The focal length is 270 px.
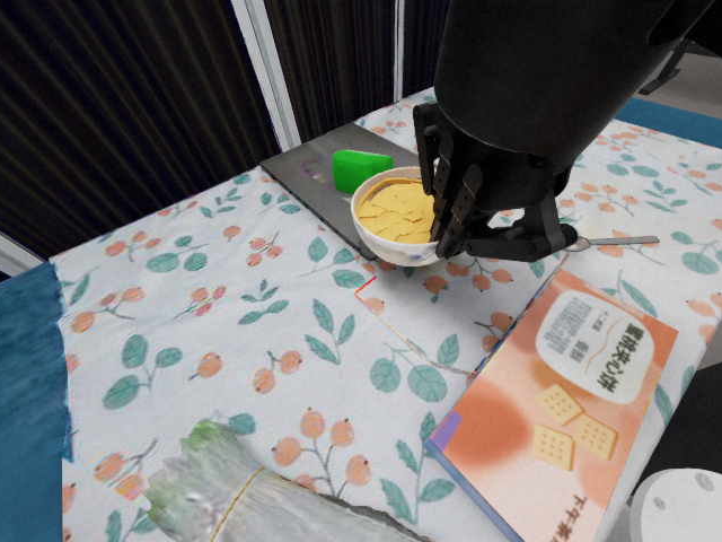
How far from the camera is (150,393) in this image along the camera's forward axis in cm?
26.6

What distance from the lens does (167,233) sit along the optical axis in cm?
40.9

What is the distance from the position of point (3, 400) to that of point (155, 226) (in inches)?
9.57

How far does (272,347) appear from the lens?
0.282 meters

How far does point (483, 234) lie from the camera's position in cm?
17.1

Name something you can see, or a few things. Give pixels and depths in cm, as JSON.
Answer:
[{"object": "bowl", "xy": [416, 256], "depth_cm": 22.8}, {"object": "spoon", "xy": [584, 242], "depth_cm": 32.2}]

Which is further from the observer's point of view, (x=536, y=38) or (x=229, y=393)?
(x=229, y=393)

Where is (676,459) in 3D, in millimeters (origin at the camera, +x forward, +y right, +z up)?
(464, 579, -345)

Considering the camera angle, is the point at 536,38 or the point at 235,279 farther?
the point at 235,279

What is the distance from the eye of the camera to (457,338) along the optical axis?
0.879 ft

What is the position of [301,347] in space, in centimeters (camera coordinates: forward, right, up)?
(27.9, -5.9, -7.9)

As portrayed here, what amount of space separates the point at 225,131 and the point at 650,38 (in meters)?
0.649

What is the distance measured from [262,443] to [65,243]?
652 millimetres

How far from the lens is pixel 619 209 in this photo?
35.5 cm

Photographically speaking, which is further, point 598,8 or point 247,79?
point 247,79

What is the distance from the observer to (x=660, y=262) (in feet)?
0.979

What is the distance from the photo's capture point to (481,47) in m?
0.084

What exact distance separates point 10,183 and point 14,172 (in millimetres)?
23
